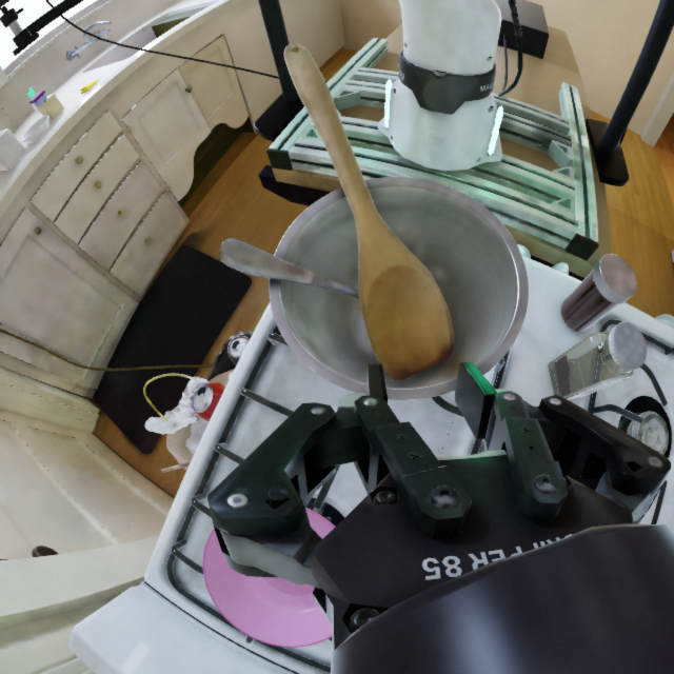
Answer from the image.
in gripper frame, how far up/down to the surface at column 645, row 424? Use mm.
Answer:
down: 105 millimetres
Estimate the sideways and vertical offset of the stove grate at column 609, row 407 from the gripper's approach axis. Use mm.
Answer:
right: 219 millimetres and down: 70 millimetres
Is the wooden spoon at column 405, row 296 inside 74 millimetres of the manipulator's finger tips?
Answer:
no
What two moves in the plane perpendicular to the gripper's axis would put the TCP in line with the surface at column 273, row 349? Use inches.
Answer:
left: 4.5 inches and down: 1.9 inches
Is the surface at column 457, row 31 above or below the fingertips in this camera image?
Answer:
above
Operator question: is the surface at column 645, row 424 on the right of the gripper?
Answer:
yes
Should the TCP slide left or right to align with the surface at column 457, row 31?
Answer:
right
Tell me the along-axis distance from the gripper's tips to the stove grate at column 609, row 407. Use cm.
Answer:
about 7.9 centimetres
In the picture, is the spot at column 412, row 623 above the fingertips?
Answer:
no
